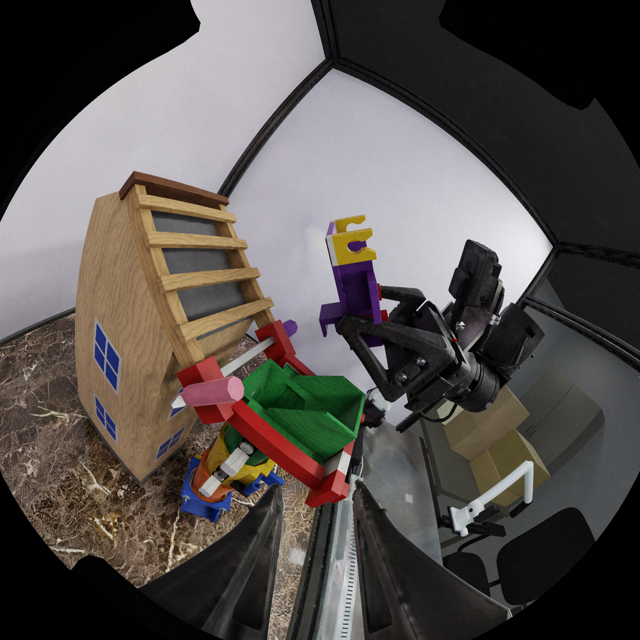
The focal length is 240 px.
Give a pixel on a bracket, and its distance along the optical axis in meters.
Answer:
(269, 438), 0.140 meters

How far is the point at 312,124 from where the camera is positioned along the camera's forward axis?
1.984 feet

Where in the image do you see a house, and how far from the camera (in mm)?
[170, 293], 132 mm

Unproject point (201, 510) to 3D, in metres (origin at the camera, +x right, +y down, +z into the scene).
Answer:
(-0.179, 0.288, 0.259)

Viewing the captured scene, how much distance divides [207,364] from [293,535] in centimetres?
42.8

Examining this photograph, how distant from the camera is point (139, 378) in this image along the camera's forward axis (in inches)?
6.25

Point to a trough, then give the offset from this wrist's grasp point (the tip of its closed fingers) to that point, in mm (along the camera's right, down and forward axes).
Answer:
(347,258), offset (17, -109, 62)

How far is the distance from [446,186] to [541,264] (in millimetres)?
456

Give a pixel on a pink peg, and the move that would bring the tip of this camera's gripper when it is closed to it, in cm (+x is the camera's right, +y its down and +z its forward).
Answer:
[207,391], offset (-5.7, -3.5, 2.9)

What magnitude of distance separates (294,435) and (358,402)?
0.197ft

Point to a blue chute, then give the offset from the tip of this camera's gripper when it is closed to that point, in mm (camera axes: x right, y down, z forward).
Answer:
(211,512), offset (-165, 223, 182)

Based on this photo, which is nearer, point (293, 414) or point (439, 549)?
point (293, 414)

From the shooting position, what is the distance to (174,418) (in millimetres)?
222

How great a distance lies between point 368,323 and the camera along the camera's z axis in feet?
0.547

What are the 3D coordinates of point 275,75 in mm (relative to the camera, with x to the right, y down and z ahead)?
(-126, -686, 430)

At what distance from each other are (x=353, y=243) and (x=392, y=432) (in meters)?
0.851

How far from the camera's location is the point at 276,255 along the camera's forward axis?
0.757 m

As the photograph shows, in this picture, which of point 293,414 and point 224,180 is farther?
point 224,180

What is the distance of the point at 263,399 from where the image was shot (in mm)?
219

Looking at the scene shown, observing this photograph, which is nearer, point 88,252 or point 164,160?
point 88,252

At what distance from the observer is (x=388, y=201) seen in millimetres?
651

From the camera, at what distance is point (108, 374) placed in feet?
0.589
